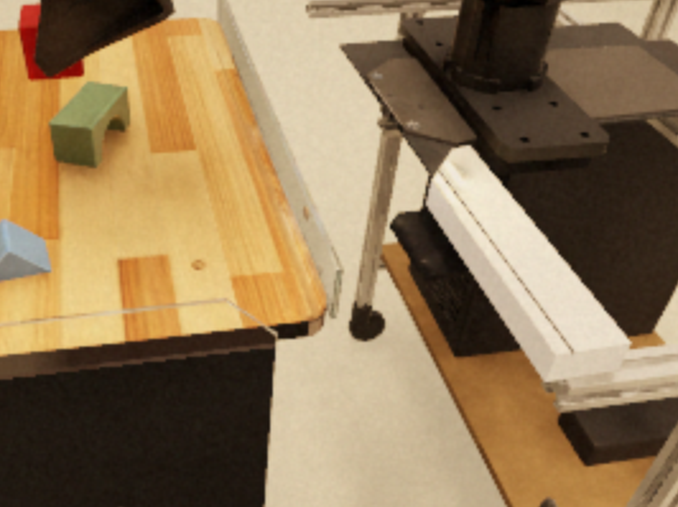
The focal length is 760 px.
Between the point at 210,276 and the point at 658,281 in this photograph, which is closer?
the point at 210,276

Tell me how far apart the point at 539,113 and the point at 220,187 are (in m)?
0.21

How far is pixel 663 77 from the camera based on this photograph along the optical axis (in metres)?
0.61

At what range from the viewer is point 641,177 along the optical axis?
78.2 centimetres

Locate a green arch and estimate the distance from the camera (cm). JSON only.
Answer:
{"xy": [93, 100], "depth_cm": 48.0}

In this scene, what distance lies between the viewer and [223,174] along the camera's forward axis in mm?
483

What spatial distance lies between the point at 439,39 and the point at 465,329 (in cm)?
36.7

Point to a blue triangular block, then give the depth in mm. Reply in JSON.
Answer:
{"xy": [19, 248], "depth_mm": 381}

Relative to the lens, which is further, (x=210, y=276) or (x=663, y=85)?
(x=663, y=85)

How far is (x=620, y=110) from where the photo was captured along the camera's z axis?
564 mm

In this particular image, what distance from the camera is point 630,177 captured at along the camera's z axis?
2.553ft

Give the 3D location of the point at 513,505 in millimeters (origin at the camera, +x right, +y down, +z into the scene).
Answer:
(162, 241, 749)

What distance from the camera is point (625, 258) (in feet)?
2.80

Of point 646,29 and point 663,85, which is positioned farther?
point 646,29

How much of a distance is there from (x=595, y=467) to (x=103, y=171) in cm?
58.2

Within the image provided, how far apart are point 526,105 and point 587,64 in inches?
4.94

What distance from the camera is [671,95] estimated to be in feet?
1.93

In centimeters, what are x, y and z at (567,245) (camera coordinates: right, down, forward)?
(22.7, -0.8, 81.7)

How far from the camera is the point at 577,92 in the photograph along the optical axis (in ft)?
1.90
